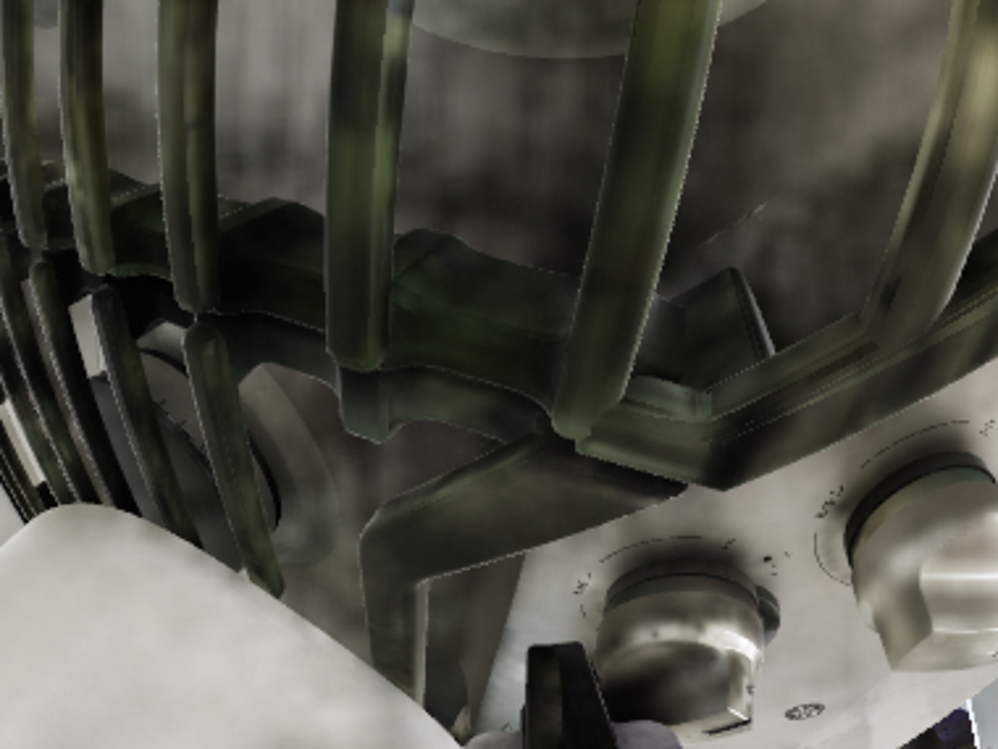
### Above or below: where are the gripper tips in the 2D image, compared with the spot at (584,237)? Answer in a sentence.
The gripper tips appear below the spot at (584,237) in the 2D image.

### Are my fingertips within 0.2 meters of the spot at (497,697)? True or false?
true

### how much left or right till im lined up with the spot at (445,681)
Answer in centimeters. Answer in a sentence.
The off-center distance of the spot at (445,681) from the gripper centerline is 4.4 centimeters to the left.

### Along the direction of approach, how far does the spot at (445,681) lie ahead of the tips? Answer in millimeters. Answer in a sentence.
Looking down the gripper's axis, the fingertips are behind the spot at (445,681) by 140 millimeters.

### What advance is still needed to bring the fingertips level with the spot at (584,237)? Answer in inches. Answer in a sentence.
Looking down the gripper's axis, the fingertips are behind the spot at (584,237) by 1.1 inches.

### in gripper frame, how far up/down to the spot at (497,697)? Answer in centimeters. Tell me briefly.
It's 6.7 centimeters down.

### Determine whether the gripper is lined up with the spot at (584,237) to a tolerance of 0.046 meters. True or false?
false

